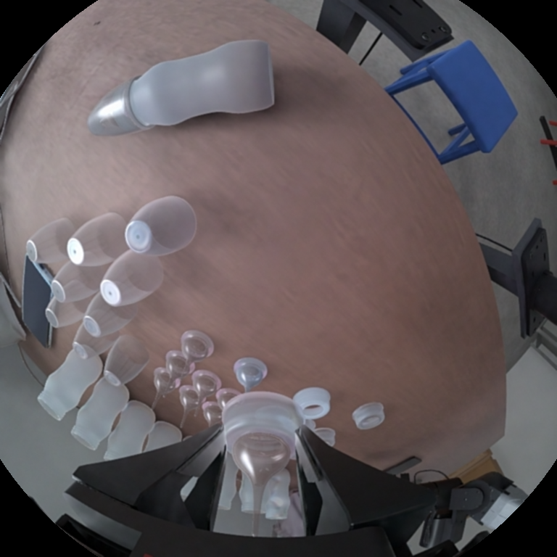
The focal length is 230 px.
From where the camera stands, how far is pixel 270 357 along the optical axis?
21.7 cm

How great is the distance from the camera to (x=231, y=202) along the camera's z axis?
16.3 cm

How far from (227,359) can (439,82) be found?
72.9 centimetres

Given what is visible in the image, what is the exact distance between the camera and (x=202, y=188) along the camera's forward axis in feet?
0.52

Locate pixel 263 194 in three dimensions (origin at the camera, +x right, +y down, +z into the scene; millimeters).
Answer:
(-11, -62, 161)

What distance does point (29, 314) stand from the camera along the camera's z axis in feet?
0.64

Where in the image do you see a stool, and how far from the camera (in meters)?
(485, 133), 0.331 meters

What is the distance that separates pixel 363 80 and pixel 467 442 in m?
0.85

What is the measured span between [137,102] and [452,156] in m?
0.80

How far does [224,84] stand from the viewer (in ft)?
0.30

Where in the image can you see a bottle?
(224, 83)

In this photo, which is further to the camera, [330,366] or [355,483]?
[330,366]

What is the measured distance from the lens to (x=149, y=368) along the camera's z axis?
0.751 feet

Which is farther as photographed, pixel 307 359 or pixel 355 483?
pixel 307 359

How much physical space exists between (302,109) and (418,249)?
0.495 ft

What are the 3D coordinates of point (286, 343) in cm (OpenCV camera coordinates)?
(0.7, 6.1, 21.0)

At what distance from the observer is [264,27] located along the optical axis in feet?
0.34

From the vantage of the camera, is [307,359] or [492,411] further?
[492,411]

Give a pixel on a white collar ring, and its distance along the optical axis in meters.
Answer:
(264, 413), 0.089 meters

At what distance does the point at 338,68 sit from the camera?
12.0 cm
